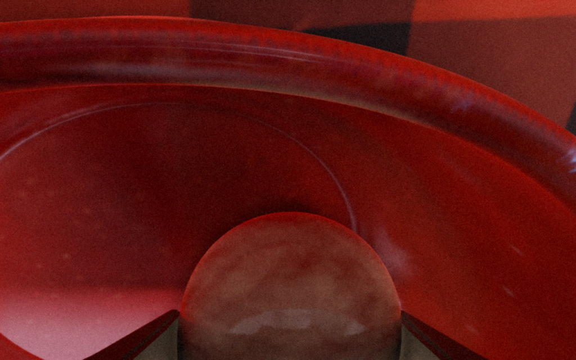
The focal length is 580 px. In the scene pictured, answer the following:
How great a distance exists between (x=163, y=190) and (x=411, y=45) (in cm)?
5.7

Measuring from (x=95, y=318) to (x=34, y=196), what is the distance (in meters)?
0.04

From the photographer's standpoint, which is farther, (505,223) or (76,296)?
(76,296)

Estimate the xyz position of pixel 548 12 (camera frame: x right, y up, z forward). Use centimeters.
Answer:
(5.0, 3.2, 11.1)

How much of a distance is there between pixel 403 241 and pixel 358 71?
0.300 ft

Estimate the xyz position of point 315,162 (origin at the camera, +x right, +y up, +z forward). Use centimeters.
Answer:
(0.6, 0.4, 12.2)

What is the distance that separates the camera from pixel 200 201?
0.12 m

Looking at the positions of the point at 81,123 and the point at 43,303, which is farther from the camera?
the point at 43,303

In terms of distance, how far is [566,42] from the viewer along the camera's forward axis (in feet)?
0.38

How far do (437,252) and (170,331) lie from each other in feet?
0.20

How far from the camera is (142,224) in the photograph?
0.12 metres

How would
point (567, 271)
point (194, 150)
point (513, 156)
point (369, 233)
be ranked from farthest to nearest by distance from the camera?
point (369, 233) → point (194, 150) → point (567, 271) → point (513, 156)

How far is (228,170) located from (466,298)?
0.194ft

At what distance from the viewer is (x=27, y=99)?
9.7 cm

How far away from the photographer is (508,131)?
53 mm

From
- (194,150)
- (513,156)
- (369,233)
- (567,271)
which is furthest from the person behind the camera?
(369,233)

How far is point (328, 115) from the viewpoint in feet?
0.35

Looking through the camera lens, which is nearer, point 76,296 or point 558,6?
point 558,6

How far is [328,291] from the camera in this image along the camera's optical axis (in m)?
0.10

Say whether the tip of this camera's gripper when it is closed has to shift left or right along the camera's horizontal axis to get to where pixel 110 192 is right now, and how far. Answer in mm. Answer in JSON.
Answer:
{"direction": "left", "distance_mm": 35}

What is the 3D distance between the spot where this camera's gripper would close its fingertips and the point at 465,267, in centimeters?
4.1

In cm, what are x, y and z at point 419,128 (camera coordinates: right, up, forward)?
(2.2, 0.8, 9.6)

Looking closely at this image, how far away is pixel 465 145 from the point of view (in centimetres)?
8.6

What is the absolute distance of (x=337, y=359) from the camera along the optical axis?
0.305ft

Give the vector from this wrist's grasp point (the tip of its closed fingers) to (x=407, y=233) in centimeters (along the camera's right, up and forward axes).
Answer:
(2.8, 1.9, 0.7)
